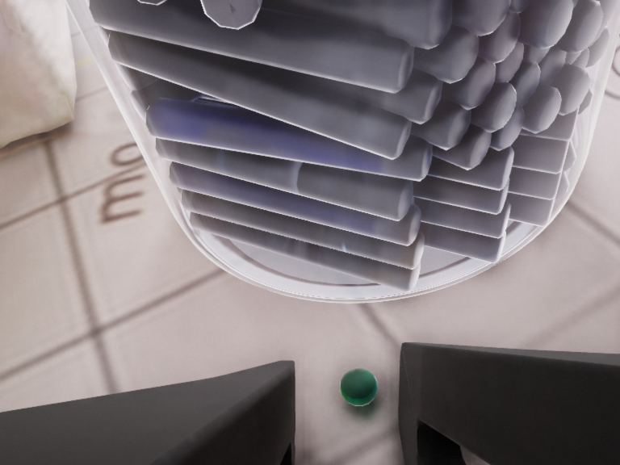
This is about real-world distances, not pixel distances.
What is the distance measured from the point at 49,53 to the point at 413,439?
149 millimetres

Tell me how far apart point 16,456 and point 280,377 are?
0.039 meters

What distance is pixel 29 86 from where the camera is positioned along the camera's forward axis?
0.155 meters

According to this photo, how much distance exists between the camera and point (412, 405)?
7.6cm

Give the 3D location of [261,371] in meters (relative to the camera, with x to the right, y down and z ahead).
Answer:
(-0.005, 0.016, 0.063)

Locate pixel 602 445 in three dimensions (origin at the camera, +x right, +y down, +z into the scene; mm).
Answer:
(17, 12, 31)

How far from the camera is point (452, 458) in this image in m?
0.073

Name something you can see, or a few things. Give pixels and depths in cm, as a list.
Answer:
- small green bead [352, 383]: 9.1 cm

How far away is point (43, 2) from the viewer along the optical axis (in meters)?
0.181

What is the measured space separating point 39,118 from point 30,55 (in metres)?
0.018

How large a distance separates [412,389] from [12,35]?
0.139 m

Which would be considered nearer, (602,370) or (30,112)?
(602,370)

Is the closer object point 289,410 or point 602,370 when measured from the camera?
point 602,370

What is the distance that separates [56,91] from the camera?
16.1 centimetres

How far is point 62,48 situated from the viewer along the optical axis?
179 millimetres

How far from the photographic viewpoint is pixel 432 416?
6.6 cm

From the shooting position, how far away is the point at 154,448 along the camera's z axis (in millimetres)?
22

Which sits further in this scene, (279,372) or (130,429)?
(279,372)
